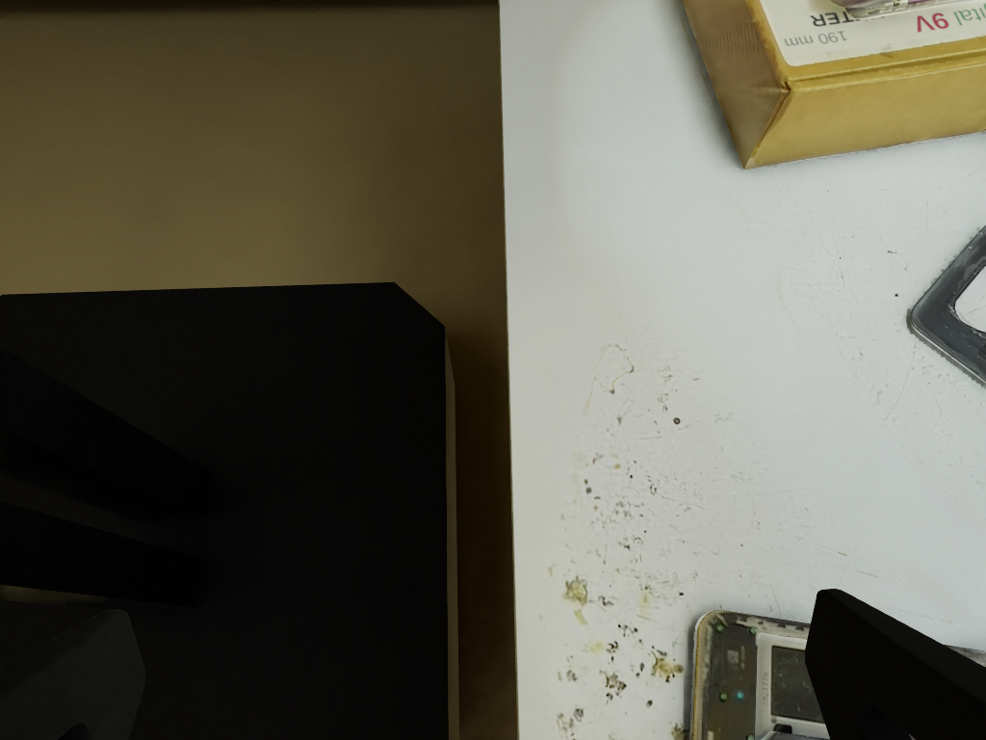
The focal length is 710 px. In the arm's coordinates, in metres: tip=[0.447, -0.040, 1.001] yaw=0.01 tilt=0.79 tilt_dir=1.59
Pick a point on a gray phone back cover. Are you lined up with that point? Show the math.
Gray phone back cover: pixel (940, 327)
Going straight down, the gripper lands at: (495, 642)
Offset right in the image ≈ 0.209 m
Offset up in the image ≈ 0.128 m
Image right, in the arm's axes = (cos(yaw), sin(yaw)) = (cos(0.01), sin(0.01)) = (1.000, 0.010)
Image up, in the arm's axes = (-sin(yaw), cos(yaw)) = (-0.010, 1.000)
Move = offset right * image right + offset up * image up = 0.209 * (1.000, 0.010) + 0.128 * (-0.010, 1.000) = (0.208, 0.130) m
Target = tip + move = (0.447, -0.040) + (0.208, 0.130) = (0.655, 0.090) m
Length of the move = sqrt(0.208^2 + 0.130^2) = 0.245 m
Lined up (within 0.02 m)? 0.245 >= 0.02, so no
